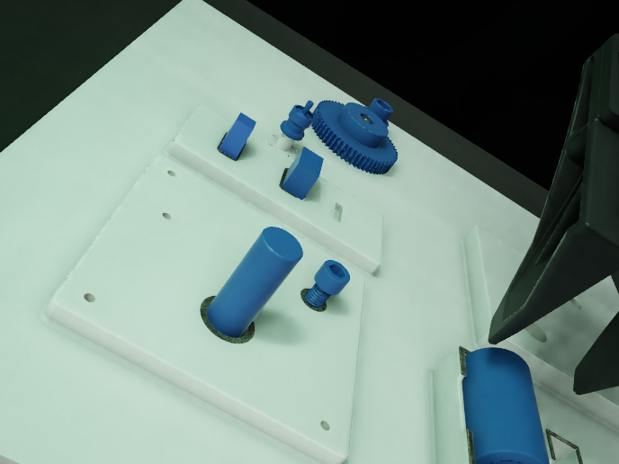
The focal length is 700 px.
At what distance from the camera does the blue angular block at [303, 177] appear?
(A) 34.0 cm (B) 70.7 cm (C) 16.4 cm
(A) 34.0 cm
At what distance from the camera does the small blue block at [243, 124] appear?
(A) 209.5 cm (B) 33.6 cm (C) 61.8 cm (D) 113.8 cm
(B) 33.6 cm
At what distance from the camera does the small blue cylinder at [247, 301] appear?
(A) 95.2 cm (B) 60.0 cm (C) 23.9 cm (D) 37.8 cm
(C) 23.9 cm
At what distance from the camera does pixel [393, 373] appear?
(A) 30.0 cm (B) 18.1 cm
(A) 30.0 cm
